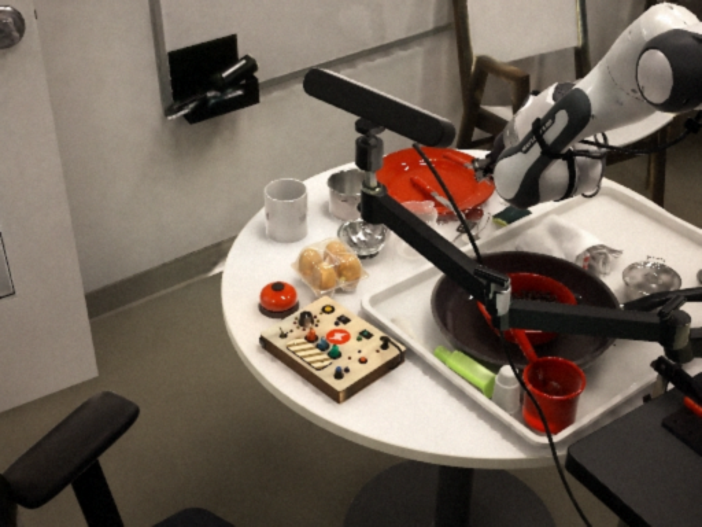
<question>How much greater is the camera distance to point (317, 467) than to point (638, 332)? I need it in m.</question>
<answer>It's 1.52 m deeper.</answer>
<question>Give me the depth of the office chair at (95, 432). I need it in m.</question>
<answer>That's 1.63 m.</answer>
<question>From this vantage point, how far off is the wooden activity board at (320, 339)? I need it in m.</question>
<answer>Approximately 1.71 m.</answer>
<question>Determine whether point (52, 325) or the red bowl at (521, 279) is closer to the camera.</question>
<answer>The closer one is the red bowl at (521, 279).</answer>
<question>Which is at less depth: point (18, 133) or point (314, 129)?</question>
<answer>That's point (18, 133).</answer>
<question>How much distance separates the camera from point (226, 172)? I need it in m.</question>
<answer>Depth: 2.99 m.</answer>
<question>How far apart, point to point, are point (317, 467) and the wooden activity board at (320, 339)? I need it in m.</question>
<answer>Looks like 0.87 m.</answer>
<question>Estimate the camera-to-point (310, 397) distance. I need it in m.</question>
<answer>Close to 1.64 m.</answer>
